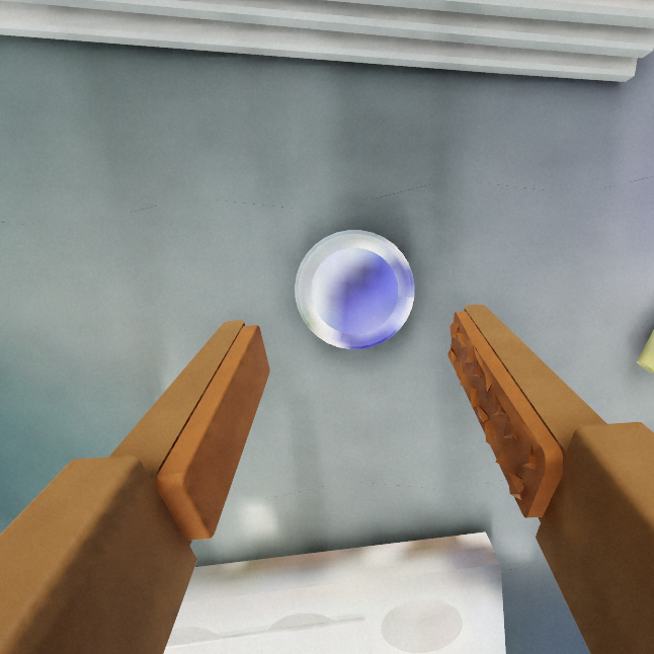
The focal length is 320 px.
Of point [86, 567] and point [239, 637], the shallower in depth is point [86, 567].
In camera coordinates, point [65, 237] has a depth of 10.1cm.
Comparing how far point [439, 65] and point [203, 235] are from the camera, the nearer is point [439, 65].
Of point [280, 541] and point [470, 198], the camera is farther from point [280, 541].
The actual distance between point [203, 235] and point [239, 637] is close to 12.7cm.
